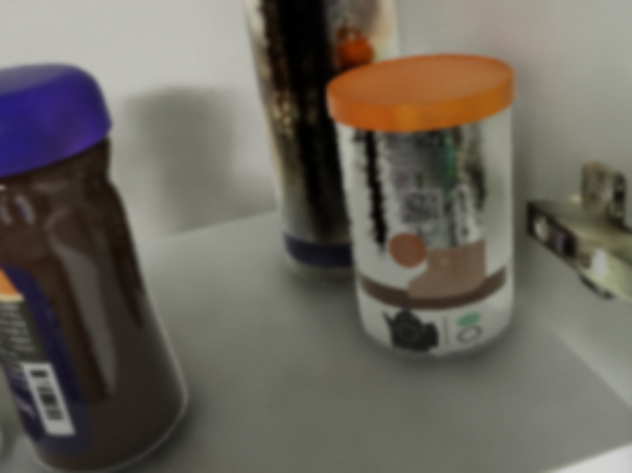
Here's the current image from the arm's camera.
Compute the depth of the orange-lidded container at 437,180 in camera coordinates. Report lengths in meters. 0.249
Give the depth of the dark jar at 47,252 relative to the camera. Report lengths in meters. 0.217
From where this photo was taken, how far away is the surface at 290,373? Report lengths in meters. 0.296
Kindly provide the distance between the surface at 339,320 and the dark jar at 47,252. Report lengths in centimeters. 15.0
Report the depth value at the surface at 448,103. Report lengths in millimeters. 233
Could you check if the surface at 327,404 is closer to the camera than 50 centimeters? yes
